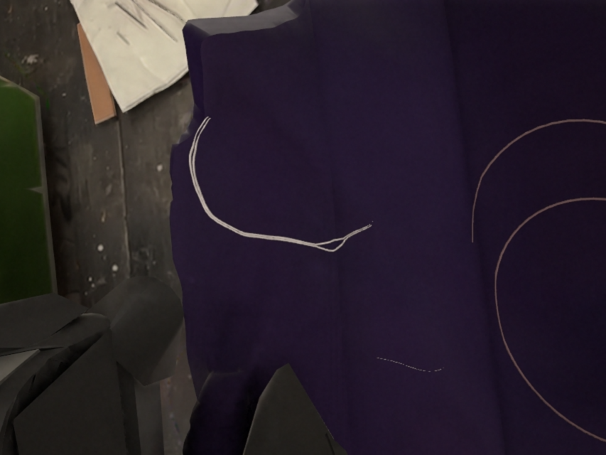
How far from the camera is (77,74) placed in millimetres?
223

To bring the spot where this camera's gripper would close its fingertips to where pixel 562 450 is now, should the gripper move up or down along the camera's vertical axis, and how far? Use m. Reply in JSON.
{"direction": "down", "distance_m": 0.023}

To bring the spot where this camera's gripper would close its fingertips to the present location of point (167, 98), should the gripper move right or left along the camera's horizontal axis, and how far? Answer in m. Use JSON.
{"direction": "left", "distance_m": 0.038}

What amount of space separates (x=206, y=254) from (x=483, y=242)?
0.254ft

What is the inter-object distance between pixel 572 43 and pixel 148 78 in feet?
0.463

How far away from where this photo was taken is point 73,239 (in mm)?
214

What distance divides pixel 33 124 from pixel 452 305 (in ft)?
0.558

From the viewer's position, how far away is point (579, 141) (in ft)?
0.459

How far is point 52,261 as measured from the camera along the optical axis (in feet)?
0.670

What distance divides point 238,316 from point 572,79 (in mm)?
106

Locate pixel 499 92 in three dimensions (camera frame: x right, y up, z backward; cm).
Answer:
(5.3, 3.7, -14.8)

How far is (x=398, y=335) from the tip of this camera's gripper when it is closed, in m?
0.053

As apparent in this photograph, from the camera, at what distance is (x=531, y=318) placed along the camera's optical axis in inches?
5.52

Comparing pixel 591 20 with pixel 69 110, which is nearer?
pixel 591 20

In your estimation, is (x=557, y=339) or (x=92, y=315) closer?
(x=92, y=315)

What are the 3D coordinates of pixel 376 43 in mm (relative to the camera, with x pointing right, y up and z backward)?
(20, 50, -148)

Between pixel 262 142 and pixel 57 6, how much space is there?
0.529ft

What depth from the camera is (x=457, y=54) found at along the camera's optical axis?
0.506 feet

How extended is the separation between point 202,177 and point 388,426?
0.238ft

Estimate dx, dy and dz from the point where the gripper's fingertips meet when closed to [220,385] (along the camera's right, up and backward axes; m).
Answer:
(0.000, 0.005, 0.004)

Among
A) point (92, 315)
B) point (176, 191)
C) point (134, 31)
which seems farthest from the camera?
point (134, 31)

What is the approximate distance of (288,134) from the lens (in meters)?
0.130

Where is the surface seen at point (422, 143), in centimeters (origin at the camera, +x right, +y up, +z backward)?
(3.2, 2.3, -14.6)

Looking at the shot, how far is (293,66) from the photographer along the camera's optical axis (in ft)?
0.446

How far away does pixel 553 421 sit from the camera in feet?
0.445

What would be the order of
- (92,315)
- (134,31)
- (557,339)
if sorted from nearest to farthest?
(92,315)
(557,339)
(134,31)

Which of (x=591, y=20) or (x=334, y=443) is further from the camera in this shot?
(x=591, y=20)
